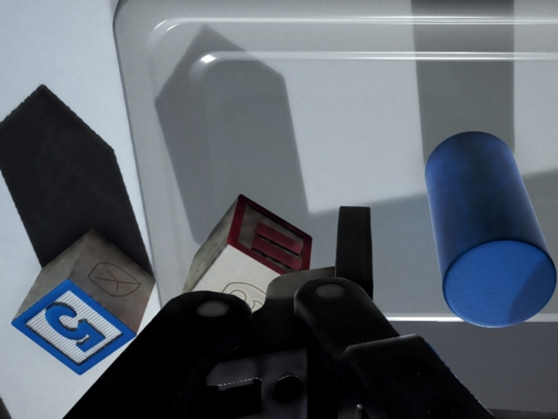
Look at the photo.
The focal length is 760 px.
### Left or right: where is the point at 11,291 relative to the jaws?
Left

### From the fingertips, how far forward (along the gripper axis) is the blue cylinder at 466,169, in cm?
5.1 cm

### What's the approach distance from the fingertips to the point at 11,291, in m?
0.088 m

